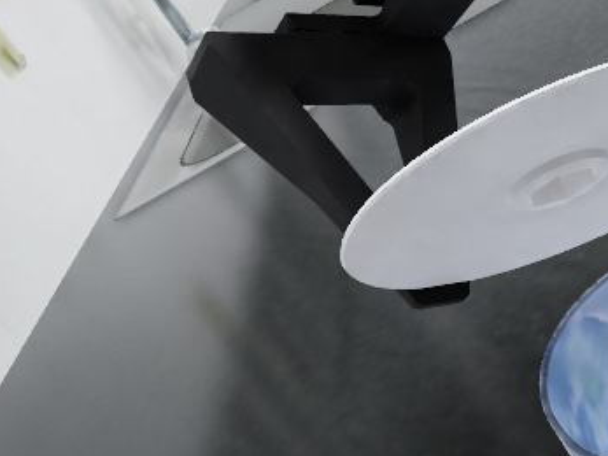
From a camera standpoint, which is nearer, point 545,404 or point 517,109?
point 517,109

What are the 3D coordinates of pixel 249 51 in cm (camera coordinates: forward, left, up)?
(19.9, 1.2, 4.0)

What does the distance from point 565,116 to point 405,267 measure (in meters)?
0.052

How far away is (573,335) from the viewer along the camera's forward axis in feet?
0.782

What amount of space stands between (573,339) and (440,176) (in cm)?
12.7

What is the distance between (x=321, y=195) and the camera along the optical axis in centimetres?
18.9

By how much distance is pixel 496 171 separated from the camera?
138 mm

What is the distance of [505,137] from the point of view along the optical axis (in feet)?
0.411

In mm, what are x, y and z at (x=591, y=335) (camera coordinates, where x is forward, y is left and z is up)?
(243, -83, -31)

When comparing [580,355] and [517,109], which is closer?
[517,109]

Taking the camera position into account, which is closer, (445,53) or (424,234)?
(424,234)

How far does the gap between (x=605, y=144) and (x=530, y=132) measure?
27 mm

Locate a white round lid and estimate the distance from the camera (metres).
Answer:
(587, 125), 0.132 metres

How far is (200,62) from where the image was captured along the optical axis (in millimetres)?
201

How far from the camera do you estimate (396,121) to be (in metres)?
0.225

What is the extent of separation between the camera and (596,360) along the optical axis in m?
0.244

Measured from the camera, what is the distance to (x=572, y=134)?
0.437ft

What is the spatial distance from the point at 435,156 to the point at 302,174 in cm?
7.0
